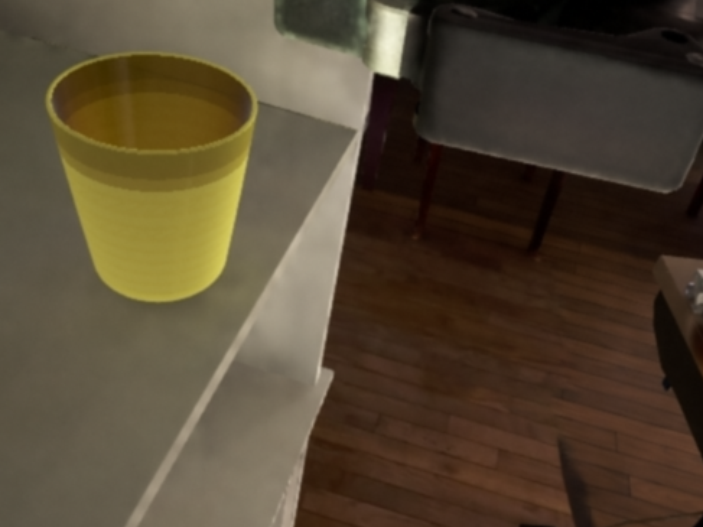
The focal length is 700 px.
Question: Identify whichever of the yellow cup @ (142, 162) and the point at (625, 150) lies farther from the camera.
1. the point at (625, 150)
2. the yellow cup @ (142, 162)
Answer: 2. the yellow cup @ (142, 162)

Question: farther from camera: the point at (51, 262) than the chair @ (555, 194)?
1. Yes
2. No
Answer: 2. No

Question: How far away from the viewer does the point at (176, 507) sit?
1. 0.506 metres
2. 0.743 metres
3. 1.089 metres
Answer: 1. 0.506 metres

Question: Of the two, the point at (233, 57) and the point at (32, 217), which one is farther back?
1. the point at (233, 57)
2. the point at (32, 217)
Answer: 1. the point at (233, 57)

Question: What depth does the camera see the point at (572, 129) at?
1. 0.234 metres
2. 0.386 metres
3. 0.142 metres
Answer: 3. 0.142 metres

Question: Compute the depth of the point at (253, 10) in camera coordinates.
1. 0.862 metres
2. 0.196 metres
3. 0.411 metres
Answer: 3. 0.411 metres

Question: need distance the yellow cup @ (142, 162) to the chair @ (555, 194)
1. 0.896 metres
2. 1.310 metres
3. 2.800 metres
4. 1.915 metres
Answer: 4. 1.915 metres

